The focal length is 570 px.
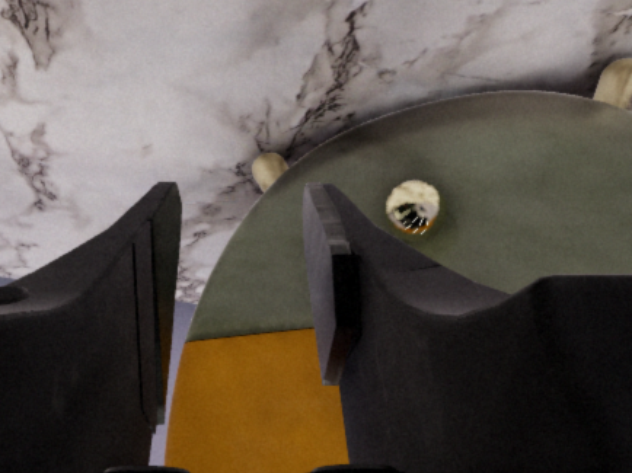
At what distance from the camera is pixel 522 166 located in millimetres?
212

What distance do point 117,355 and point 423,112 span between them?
0.18 metres

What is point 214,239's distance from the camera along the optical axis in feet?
1.25

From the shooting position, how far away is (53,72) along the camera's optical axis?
0.23 metres

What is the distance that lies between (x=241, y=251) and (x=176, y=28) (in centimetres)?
9.7

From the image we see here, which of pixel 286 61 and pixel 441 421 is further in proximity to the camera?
pixel 286 61

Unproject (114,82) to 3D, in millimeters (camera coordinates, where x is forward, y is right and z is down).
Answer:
(232, -85, -65)

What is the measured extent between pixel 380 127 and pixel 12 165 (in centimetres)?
19.6

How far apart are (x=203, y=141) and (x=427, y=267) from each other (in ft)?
0.66

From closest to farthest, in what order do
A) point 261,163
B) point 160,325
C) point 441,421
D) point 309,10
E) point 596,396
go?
point 596,396
point 441,421
point 160,325
point 309,10
point 261,163

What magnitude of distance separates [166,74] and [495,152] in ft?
0.43

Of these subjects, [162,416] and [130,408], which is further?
[162,416]

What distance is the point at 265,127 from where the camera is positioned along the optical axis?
0.862ft

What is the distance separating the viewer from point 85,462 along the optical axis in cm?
7.7

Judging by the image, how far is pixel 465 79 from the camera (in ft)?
0.77

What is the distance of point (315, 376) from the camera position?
0.21m

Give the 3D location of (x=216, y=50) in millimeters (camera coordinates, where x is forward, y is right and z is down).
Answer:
(216, -38, -72)

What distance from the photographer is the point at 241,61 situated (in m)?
0.22

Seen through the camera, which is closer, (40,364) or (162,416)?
(40,364)

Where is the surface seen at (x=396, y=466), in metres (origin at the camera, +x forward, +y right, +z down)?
(0.081, 0.011, 0.032)

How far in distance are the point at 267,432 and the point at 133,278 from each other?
0.424 feet

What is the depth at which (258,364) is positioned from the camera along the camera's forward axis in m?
0.23

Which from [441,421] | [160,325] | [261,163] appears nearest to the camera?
[441,421]
